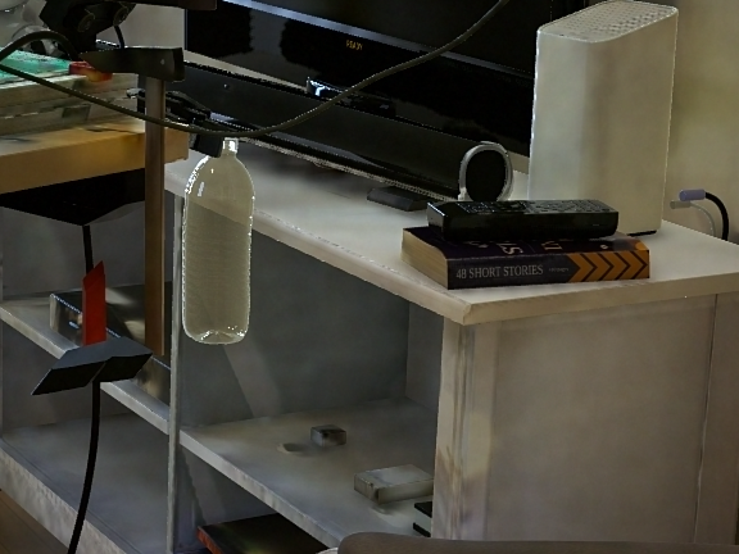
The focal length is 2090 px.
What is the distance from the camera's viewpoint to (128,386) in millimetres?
2431

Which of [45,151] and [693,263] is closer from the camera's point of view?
[45,151]

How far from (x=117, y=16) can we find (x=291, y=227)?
0.259m

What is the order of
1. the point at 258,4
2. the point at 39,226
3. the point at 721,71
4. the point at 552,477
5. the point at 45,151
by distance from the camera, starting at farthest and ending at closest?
1. the point at 39,226
2. the point at 258,4
3. the point at 721,71
4. the point at 552,477
5. the point at 45,151

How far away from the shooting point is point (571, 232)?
1806 mm

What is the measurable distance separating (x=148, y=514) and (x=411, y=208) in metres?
0.706

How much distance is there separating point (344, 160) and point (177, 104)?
0.212 meters

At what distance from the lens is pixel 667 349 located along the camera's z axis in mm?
1858

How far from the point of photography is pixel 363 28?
2339 mm

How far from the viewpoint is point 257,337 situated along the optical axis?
2.315m

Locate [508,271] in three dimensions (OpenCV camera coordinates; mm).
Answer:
(118, -5, 1763)

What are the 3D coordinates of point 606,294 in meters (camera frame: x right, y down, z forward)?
(0.202, 0.015, 1.778)

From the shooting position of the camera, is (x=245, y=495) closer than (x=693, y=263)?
No

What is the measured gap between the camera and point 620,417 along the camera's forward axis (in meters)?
1.848

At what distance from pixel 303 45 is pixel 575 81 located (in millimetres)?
588

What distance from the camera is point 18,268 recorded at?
2794 mm

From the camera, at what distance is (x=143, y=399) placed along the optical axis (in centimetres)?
238.7
